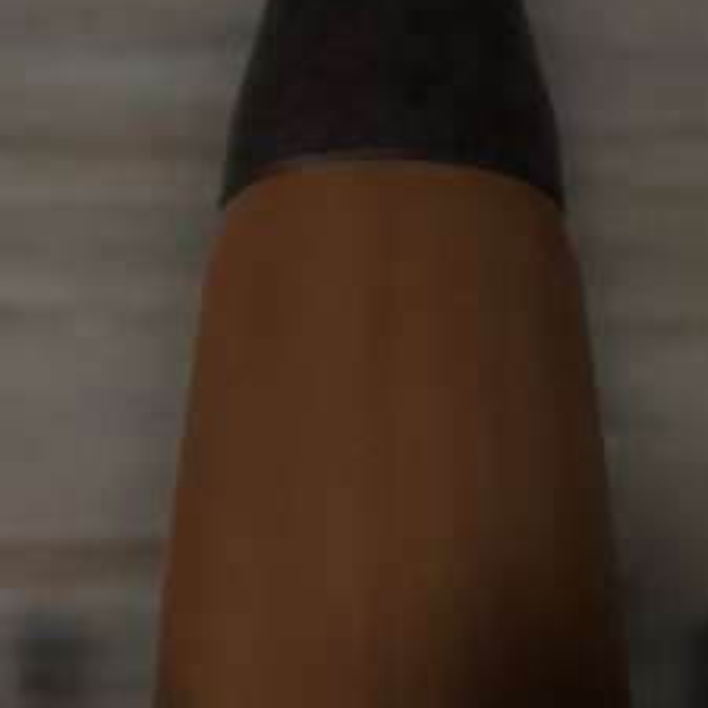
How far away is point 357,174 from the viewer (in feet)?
0.340

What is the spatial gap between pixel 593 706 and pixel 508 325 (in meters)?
0.027

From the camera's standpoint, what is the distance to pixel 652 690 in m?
0.131

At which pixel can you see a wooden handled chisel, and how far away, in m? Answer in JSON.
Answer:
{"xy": [347, 476], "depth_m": 0.096}

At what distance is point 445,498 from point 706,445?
0.153ft

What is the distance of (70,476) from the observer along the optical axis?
0.127m

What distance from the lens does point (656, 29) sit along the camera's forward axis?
0.136m

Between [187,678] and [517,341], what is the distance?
32 millimetres

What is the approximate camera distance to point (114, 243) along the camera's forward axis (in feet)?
0.422

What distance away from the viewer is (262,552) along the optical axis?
9.6 centimetres

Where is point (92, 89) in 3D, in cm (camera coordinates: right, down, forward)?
(-2.3, -2.3, 13.0)

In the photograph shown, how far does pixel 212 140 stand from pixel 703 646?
6.4cm

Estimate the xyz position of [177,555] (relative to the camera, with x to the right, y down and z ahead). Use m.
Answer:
(-0.013, 0.014, 0.103)

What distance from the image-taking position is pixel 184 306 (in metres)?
0.129

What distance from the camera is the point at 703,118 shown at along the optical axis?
136 millimetres
